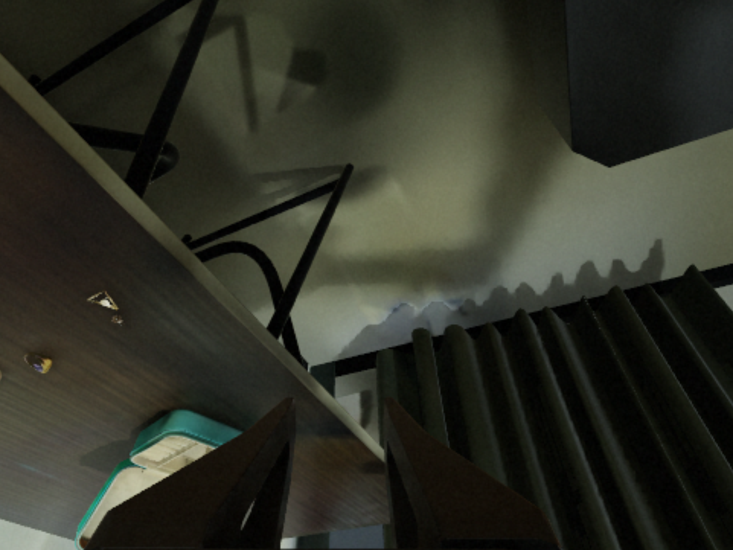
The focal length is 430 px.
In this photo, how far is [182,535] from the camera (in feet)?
0.214

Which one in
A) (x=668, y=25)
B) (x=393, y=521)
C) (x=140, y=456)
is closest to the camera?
(x=393, y=521)

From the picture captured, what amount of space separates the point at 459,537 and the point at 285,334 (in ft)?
1.977

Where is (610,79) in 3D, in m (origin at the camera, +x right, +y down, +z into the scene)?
(0.387, -0.310, 0.704)

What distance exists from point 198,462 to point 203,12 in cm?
70.0

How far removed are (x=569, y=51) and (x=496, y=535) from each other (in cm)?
77.1

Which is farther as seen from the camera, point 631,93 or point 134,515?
point 631,93

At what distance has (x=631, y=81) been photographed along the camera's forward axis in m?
0.707

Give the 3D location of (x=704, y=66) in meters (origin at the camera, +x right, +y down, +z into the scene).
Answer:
(0.526, -0.325, 0.694)

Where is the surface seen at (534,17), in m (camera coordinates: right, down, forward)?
(0.297, -0.459, 0.786)

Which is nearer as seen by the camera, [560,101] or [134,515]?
[134,515]

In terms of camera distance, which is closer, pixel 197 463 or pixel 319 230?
pixel 197 463

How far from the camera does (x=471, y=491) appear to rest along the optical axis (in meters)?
0.079

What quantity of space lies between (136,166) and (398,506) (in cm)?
44.1

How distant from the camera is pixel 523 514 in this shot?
71mm

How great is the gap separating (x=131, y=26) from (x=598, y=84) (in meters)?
0.800

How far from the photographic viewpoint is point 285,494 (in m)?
0.126

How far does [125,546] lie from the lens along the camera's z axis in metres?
0.063

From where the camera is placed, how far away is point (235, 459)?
3.59 inches

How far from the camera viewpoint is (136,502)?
73 mm

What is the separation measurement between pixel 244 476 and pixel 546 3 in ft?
2.740

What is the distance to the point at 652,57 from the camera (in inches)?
26.86

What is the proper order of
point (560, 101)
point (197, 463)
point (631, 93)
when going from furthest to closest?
point (560, 101) > point (631, 93) > point (197, 463)
